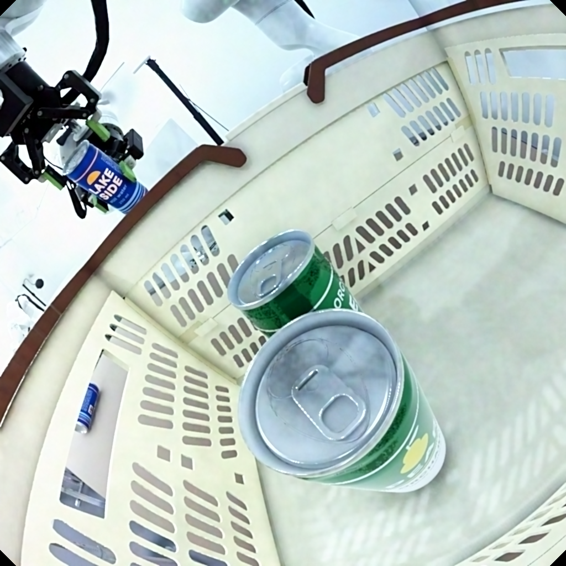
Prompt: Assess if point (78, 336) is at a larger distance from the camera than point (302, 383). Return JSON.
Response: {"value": true}

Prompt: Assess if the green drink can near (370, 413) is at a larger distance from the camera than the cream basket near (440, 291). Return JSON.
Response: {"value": false}

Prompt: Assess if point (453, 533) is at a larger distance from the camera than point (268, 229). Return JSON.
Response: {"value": false}

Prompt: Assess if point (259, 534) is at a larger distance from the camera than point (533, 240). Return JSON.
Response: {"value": false}

